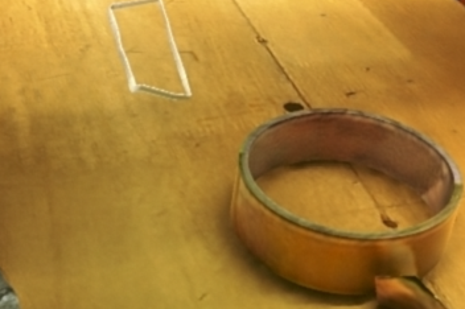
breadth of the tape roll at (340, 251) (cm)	8
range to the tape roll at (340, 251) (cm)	29
